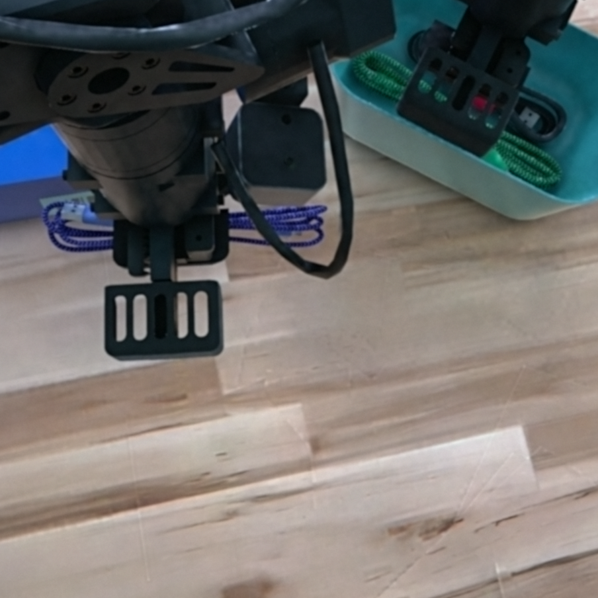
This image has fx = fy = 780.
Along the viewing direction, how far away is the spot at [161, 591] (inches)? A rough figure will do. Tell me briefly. From where the picture was taken, the spot at [161, 591] is about 19 inches away.
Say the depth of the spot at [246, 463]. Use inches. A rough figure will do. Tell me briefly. Relative to the camera, the spot at [246, 463] sits at a depth of 20 inches.
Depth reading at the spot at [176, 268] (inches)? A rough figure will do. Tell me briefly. The spot at [176, 268] is at a depth of 15 inches.
